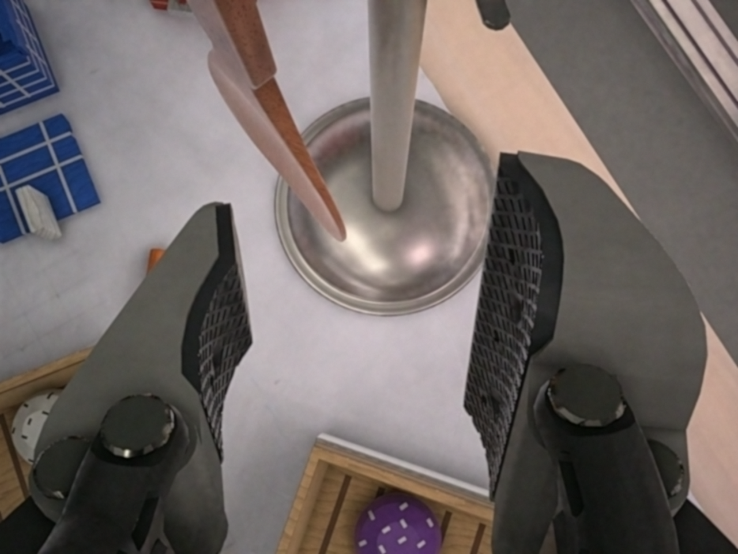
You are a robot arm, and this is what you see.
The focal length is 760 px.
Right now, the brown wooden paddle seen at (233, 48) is six centimetres from the gripper tips.
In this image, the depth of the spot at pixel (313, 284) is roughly fifty centimetres.
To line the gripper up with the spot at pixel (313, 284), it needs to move four centimetres left.
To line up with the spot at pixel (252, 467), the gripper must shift left.
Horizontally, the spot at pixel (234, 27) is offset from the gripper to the left.
